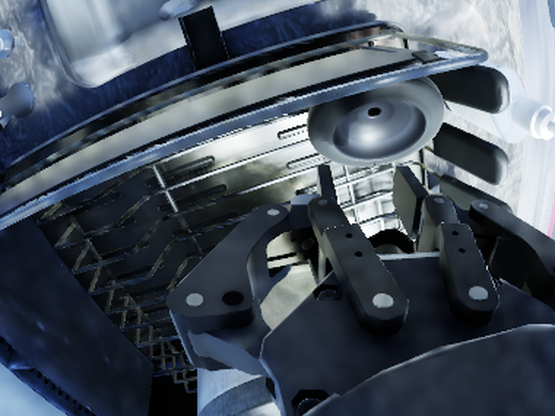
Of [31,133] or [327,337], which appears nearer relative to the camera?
[327,337]

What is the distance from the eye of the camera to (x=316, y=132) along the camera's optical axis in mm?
192

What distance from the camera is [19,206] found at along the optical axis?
14.2cm

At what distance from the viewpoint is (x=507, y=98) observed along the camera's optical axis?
132mm

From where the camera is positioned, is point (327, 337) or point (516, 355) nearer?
point (516, 355)

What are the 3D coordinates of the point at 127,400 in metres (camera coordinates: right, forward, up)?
(-0.159, 0.280, -0.201)

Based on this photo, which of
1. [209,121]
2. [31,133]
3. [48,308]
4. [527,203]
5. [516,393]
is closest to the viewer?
[516,393]

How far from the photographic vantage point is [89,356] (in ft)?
0.84

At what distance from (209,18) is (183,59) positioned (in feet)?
0.14

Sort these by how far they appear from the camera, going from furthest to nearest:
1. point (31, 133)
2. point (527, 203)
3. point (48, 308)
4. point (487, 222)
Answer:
point (527, 203), point (31, 133), point (48, 308), point (487, 222)

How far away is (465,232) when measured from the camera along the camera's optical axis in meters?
0.09

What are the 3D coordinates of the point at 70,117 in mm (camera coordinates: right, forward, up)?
(-202, 267, 84)

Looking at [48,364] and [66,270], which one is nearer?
[48,364]

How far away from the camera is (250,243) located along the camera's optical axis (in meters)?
0.10

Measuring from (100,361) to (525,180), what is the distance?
195.4 centimetres

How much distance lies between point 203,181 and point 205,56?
0.11 m

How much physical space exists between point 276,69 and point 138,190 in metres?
0.17

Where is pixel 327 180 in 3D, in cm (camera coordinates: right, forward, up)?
(2.2, 14.4, 1.2)

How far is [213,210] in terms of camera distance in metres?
0.32

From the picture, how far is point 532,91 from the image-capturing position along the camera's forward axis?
117.8 cm

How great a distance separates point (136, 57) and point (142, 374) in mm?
382

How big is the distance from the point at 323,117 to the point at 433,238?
0.333 feet

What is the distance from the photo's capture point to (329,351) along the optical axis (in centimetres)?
6.9
